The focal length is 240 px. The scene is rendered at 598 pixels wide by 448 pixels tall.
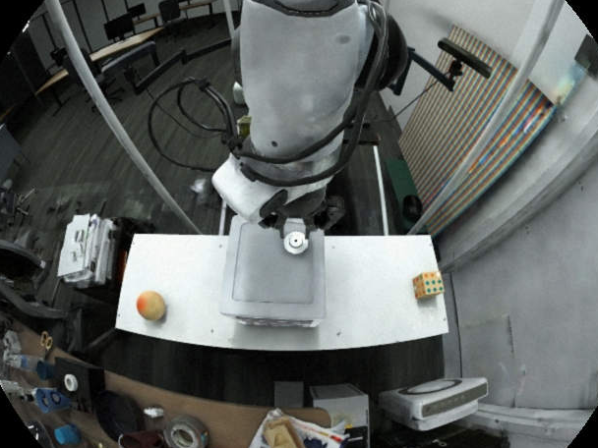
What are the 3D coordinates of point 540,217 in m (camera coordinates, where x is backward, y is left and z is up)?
(-0.654, -1.059, 0.030)

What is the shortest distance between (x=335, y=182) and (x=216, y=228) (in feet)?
2.998

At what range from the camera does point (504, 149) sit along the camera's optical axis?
28.44 inches

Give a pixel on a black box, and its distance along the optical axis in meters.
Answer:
(90, 374), 0.401 meters

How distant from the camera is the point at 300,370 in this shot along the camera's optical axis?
3.657 feet

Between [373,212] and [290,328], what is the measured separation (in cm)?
126.2

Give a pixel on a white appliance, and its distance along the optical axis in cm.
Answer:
(439,397), 67.4 cm

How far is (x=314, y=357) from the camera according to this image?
1.154m

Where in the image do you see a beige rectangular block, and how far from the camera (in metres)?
(287, 445), 0.394 metres

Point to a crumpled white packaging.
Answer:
(335, 441)

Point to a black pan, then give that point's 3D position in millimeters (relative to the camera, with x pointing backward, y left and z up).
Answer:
(108, 406), at (-401, 589, -556)

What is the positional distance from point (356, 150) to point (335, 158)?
184.1 centimetres

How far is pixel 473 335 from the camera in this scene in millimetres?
1038

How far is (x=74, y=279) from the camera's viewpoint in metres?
0.689

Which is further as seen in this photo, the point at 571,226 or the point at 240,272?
the point at 571,226

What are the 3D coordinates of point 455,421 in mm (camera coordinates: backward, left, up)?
(-806, -896, -1147)

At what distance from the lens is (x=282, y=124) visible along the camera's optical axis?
0.156 metres

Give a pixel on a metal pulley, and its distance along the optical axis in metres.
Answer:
(297, 245), 0.415 metres

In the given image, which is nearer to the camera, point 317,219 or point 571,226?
point 317,219

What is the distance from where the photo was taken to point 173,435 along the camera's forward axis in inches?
14.86

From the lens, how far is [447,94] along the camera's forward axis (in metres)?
1.070

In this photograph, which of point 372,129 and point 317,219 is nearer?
point 317,219

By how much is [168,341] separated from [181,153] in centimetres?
152.8
